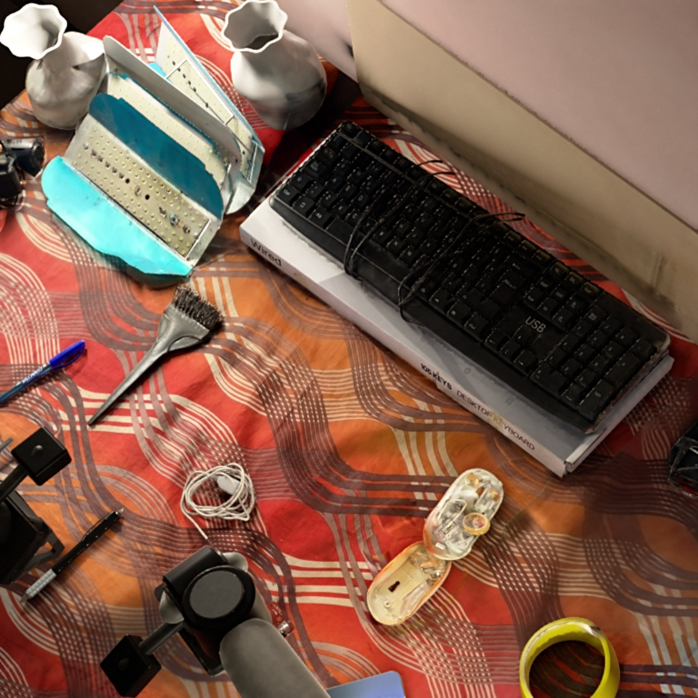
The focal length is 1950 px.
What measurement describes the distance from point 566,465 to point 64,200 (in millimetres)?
674

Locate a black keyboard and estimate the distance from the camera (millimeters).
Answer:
(464, 256), 2027 millimeters

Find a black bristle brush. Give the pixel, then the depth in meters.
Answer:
(178, 324), 2.110 meters

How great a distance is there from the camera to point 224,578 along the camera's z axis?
5.287 feet

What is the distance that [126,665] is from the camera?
5.736 ft

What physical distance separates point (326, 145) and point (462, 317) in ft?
0.903

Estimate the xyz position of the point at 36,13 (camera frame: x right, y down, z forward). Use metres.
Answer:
(-0.356, -0.383, 2.228)

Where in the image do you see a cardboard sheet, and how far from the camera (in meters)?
[466, 104], 2.033 meters

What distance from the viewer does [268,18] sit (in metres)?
2.162

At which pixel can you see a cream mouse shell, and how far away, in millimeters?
(426, 576), 1911 millimeters

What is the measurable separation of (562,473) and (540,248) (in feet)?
0.803

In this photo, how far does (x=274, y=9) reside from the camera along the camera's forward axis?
214.8cm

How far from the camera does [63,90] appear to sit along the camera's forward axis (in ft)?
7.336

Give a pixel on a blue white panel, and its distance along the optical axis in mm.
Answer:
[154,229], 2180 mm

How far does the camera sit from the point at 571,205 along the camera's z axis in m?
1.995

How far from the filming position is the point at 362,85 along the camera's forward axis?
2183 mm

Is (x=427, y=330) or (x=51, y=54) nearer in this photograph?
(x=427, y=330)

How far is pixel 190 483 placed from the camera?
6.575ft

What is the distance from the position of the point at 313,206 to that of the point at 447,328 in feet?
0.705

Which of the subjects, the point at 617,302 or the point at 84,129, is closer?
the point at 617,302

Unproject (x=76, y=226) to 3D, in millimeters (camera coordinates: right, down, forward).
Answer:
(-306, -137, 2193)

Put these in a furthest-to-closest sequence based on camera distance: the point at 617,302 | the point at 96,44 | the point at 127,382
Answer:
the point at 96,44, the point at 127,382, the point at 617,302
